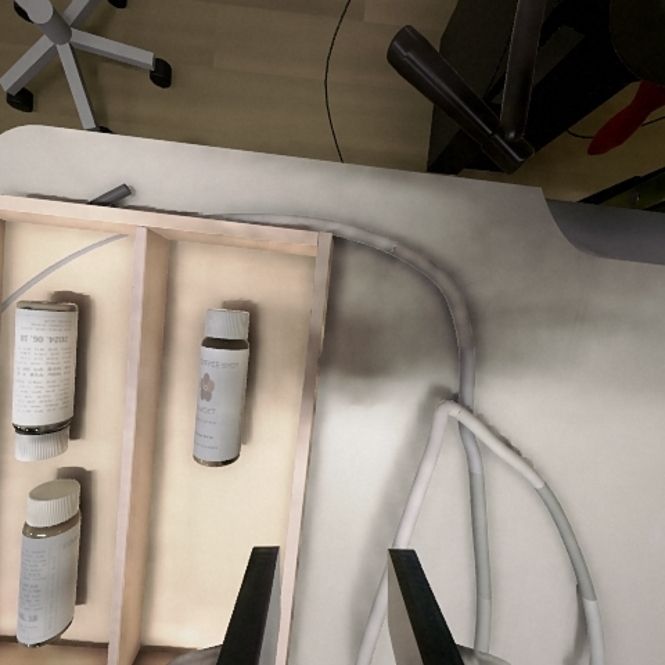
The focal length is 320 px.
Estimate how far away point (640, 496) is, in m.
0.197
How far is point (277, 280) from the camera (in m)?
0.179
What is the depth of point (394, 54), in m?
0.212
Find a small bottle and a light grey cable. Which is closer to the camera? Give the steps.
Small bottle: pixel (35, 426), depth ≈ 15.6 cm
Light grey cable: pixel (467, 338), depth ≈ 18.0 cm
Depths: 15.6 < 18.0
Closer to the camera: small bottle
